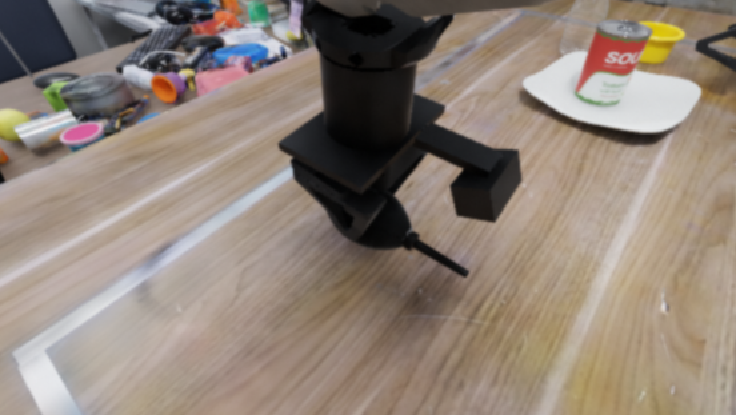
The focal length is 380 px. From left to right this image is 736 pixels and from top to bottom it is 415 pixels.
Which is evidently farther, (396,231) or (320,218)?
(320,218)

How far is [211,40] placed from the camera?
111.1 cm

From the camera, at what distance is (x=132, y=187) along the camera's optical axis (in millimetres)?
468

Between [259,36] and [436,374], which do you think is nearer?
[436,374]

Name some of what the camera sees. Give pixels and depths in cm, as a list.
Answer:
- purple cup [162, 86]: 91.6 cm
- red-orange toy [220, 26]: 120.0 cm
- white plate [558, 86]: 60.1 cm
- grey tub [79, 94]: 84.9 cm

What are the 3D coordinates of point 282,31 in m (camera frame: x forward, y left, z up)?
(1.251, 0.280, 0.577)

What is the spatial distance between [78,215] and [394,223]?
373mm

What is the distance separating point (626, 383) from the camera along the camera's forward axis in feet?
0.908

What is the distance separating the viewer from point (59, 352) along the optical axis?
0.317 metres

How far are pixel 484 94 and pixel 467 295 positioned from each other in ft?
1.265

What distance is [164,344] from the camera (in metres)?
0.317

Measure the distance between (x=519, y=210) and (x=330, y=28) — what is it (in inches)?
11.75

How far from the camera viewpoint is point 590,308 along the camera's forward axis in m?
0.322

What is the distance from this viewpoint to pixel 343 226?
0.304m

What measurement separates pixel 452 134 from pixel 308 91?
1.496ft

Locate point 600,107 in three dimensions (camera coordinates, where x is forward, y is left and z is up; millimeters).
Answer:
(551, -346, 148)

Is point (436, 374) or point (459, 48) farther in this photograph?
point (459, 48)

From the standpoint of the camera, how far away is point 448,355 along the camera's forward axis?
0.981 ft
